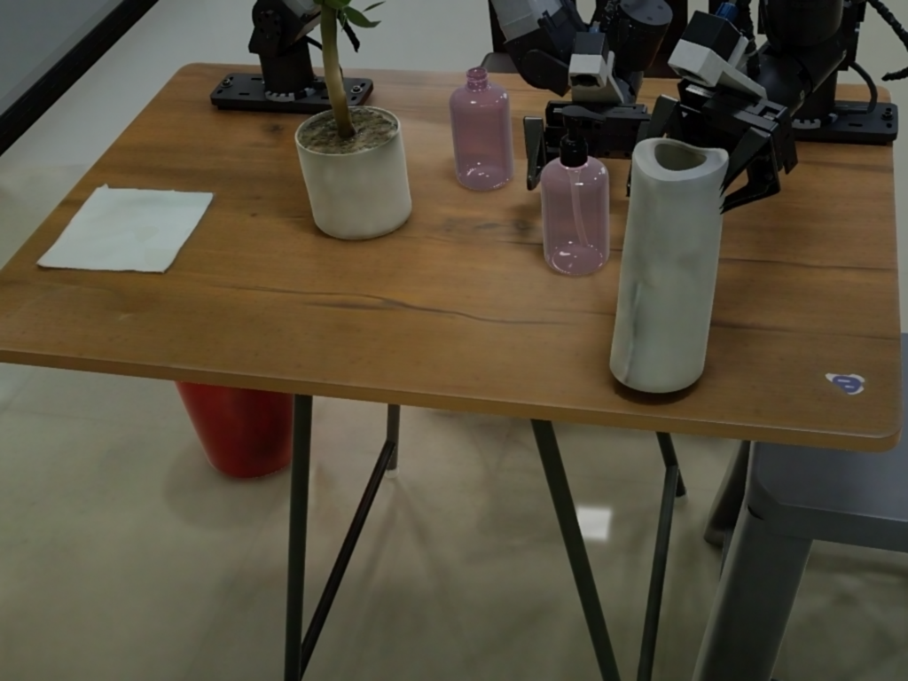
Next: overall length of the white cylinder at (666, 316). No need to be exact. Answer in a sentence. The overall length of the white cylinder at (666, 316) works out to 0.21 metres.
How much is the width of the white cylinder at (666, 316)? No need to be exact. Answer in a sentence. The estimated width of the white cylinder at (666, 316) is 0.08 metres.
How wide does the hand have to open to take the pink bottle at (574, 232)? No need to be exact. Answer in a sentence. Edge to edge, the pink bottle at (574, 232) spans 0.06 metres.
